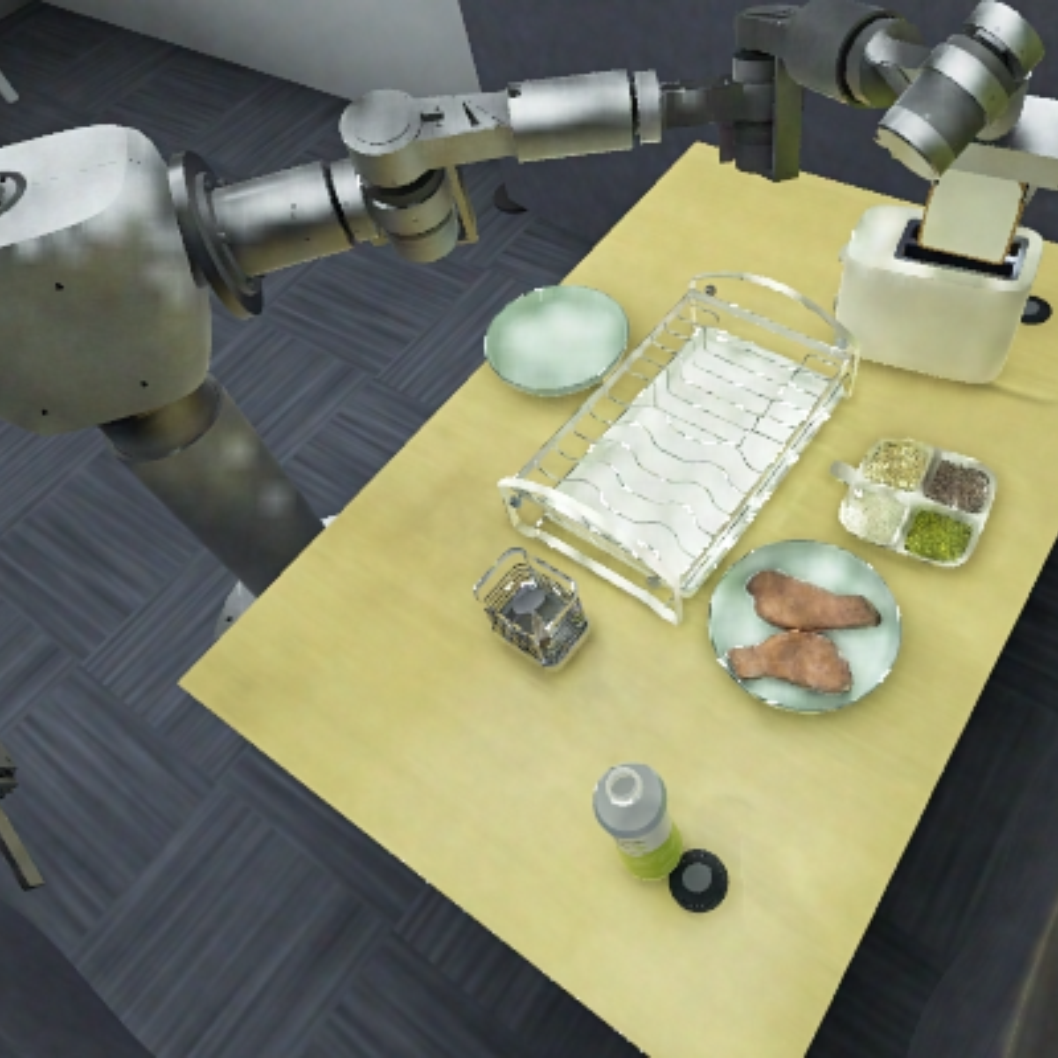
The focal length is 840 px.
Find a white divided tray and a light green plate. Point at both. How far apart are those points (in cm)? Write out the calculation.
White divided tray: pixel (903, 514), depth ≈ 100.3 cm
Light green plate: pixel (805, 556), depth ≈ 98.8 cm
Difference in the image plane ≈ 13.0 cm
Depth difference = 100.3 − 98.8 = 1.5 cm
Total distance = √(difference in the image plane² + depth difference²) = √(13.0² + 1.5²) = 13.1 cm
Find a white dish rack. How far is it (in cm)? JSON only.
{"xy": [599, 519], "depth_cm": 90.1}
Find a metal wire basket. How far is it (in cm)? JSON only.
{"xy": [572, 630], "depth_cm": 97.4}
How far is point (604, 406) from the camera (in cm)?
117.0
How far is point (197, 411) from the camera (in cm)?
105.0
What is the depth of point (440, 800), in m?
0.894
